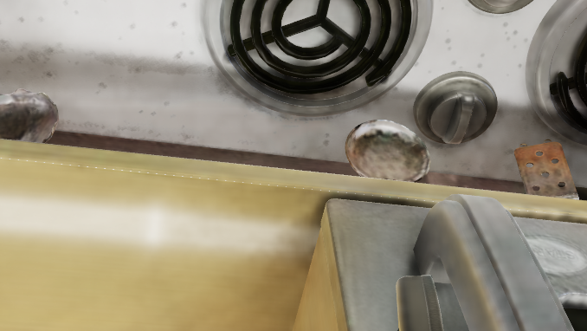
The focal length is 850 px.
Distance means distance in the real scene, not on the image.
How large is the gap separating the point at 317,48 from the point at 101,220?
25.8 centimetres

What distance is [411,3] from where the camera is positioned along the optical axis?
1.600 ft

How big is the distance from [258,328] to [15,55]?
0.278 metres

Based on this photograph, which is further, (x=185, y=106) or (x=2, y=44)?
(x=185, y=106)

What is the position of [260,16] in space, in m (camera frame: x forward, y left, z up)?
(0.473, 0.018, 0.083)

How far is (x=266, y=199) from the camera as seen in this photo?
25.9 centimetres

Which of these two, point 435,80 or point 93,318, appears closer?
point 93,318

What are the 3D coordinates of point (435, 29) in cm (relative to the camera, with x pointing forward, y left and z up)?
(50.7, -8.5, 8.1)

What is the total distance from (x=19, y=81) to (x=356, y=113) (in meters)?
0.205

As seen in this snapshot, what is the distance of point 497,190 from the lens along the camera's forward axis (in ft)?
1.869

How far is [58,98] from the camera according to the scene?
0.514m

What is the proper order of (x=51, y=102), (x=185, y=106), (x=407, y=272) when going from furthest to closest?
1. (x=185, y=106)
2. (x=51, y=102)
3. (x=407, y=272)

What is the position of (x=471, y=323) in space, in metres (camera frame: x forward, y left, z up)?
(0.198, -0.042, -0.037)

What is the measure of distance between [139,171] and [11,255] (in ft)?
0.169

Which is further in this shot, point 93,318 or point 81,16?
point 81,16

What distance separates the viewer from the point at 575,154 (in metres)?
0.572

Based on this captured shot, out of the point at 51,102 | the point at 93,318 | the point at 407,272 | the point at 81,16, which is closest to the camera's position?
the point at 407,272

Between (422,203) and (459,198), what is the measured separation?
0.136ft

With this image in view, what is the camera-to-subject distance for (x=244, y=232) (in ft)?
0.874

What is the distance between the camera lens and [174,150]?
1.755 ft

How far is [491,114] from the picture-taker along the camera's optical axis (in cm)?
54.0

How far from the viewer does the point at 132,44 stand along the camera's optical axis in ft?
1.630

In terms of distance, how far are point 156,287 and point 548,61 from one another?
325 mm
